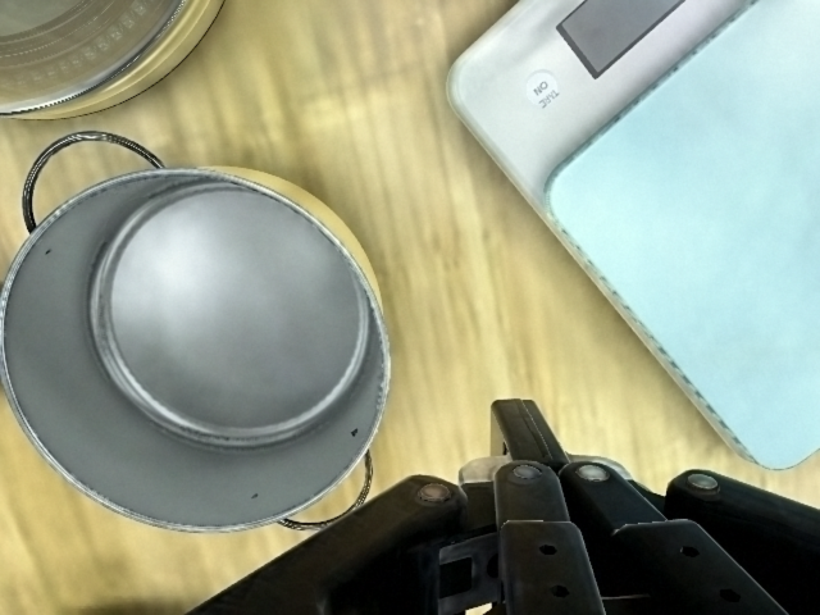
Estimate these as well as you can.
the point at <657, 436> left or right of hand ... right
up/down move to align with the small silver metal pot seen at <115, 323> (tool frame) ... up 0.4 centimetres
jaw tips to the small silver metal pot seen at <115, 323> forward along the approach axis ... 9.6 centimetres
